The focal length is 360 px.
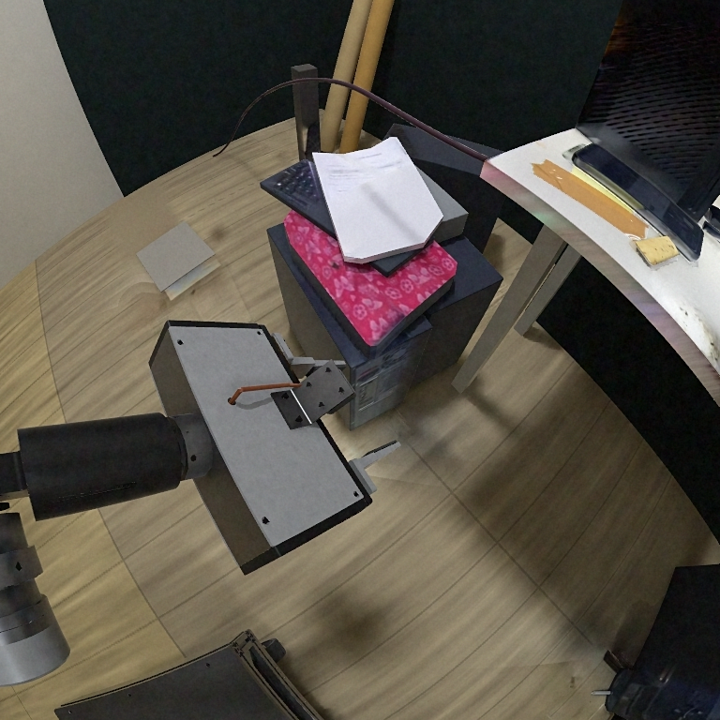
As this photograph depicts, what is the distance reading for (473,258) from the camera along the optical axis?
0.77 metres

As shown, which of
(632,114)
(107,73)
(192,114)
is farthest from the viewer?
(192,114)

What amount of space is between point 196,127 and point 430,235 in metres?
1.60

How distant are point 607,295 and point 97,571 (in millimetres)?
1733

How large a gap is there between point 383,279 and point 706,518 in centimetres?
148.6

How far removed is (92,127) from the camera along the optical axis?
1104mm

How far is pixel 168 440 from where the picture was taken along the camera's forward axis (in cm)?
15.5

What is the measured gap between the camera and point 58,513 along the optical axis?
10.8 cm

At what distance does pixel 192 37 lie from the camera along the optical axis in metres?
1.08

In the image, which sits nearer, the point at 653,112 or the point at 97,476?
the point at 97,476

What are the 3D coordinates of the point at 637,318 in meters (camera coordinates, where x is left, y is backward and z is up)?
(-0.797, -0.829, 0.120)

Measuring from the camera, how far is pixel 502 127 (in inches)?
44.33

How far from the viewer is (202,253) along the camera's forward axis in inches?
51.07

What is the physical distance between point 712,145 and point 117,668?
5.403 ft

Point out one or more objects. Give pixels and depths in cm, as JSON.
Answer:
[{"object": "black phone", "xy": [682, 236], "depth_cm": 25.3}, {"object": "papers", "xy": [371, 188], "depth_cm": 74.0}, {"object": "black keyboard", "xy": [308, 195], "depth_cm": 74.7}, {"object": "black computer case", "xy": [401, 357], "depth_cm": 72.8}, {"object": "cardboard tube", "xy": [380, 24], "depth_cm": 103.4}, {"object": "pink patterned slab", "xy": [356, 294], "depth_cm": 64.8}]

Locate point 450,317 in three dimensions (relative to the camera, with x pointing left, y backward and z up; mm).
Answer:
(-195, -765, 92)

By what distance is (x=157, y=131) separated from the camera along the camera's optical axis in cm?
136.6

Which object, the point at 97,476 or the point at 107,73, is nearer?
the point at 97,476
